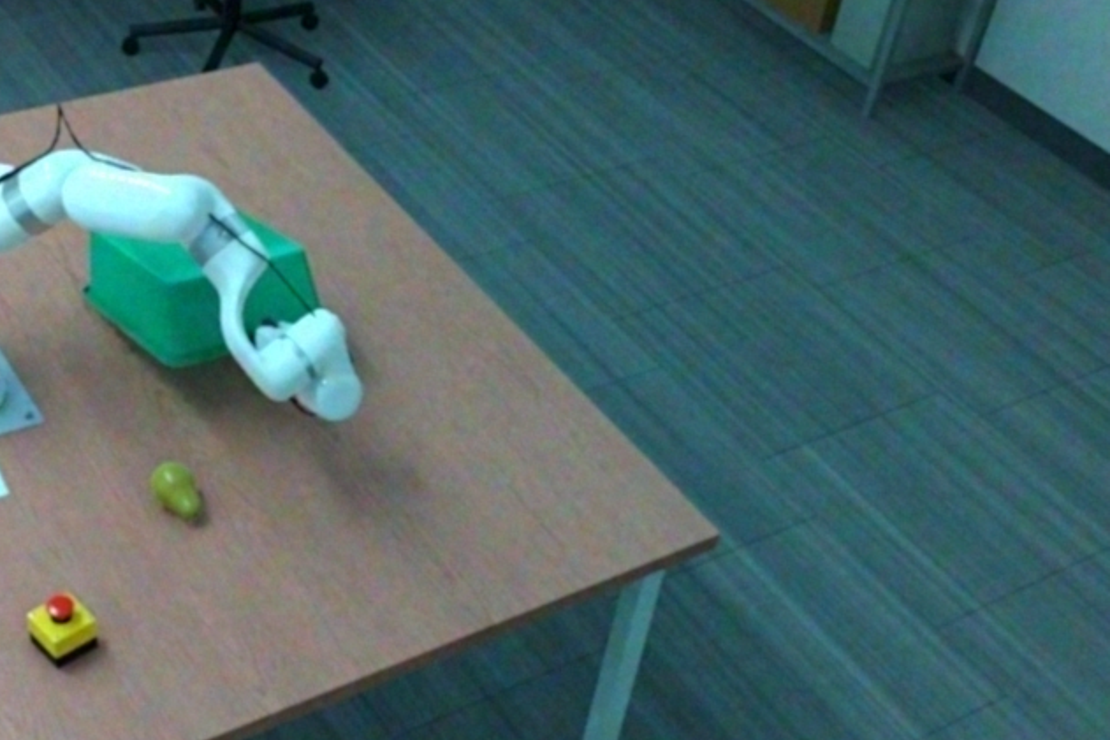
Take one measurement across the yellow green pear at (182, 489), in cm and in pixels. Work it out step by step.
Real span ≈ 8.4 cm
Endpoints: (153, 472), (200, 501)
Span in the image = √((200 − 153)² + (501 − 472)²) = 55 px
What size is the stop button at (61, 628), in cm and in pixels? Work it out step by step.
Real span ≈ 8.8 cm
Endpoints: (41, 606), (84, 654)
Span in the image = √((84 − 41)² + (654 − 606)²) = 64 px
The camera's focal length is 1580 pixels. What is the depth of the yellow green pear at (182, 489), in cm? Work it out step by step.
Depth = focal length × real span / span in the image = 1580 × 8.4 / 55 = 241.3 cm
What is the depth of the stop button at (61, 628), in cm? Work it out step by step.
Depth = focal length × real span / span in the image = 1580 × 8.8 / 64 = 217.3 cm
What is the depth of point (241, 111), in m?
3.241
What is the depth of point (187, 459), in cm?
248.9
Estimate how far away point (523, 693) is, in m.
3.180
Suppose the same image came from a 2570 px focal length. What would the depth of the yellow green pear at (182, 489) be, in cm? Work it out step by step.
Depth = focal length × real span / span in the image = 2570 × 8.4 / 55 = 392.5 cm
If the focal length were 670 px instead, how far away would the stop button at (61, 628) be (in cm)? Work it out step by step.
Depth = focal length × real span / span in the image = 670 × 8.8 / 64 = 92.1 cm
